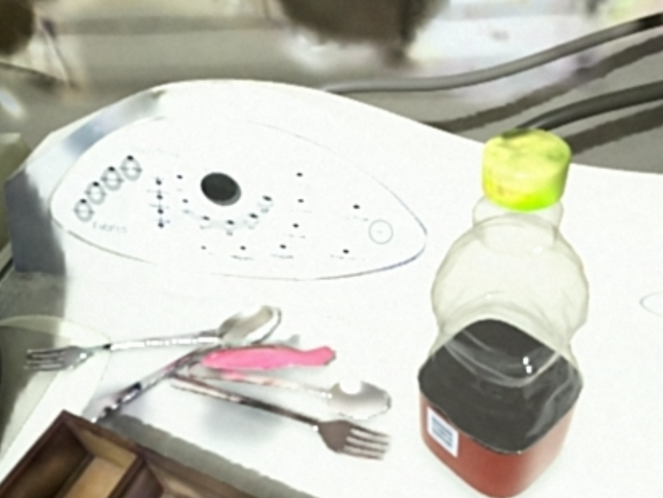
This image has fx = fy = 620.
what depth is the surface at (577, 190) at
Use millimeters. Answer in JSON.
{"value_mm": 501}
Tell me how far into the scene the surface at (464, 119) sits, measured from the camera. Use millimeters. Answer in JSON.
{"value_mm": 825}
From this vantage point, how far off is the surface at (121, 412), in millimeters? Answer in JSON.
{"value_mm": 486}
